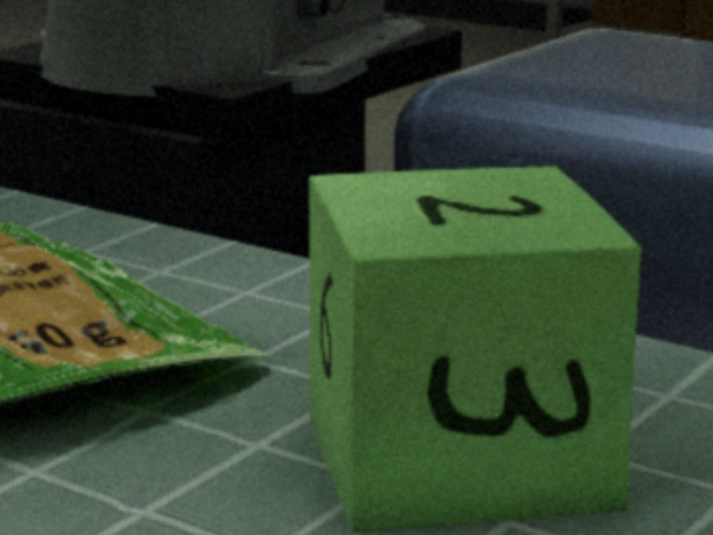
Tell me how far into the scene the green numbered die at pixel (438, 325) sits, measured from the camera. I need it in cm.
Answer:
39.8
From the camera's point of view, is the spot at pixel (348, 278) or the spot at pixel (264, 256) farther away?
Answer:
spot at pixel (264, 256)
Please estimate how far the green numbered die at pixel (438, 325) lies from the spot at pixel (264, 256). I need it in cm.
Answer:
22.1
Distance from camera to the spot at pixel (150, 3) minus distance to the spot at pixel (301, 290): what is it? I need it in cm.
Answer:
21.0
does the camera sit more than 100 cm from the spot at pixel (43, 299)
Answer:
no
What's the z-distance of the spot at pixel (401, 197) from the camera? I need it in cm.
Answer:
43.5
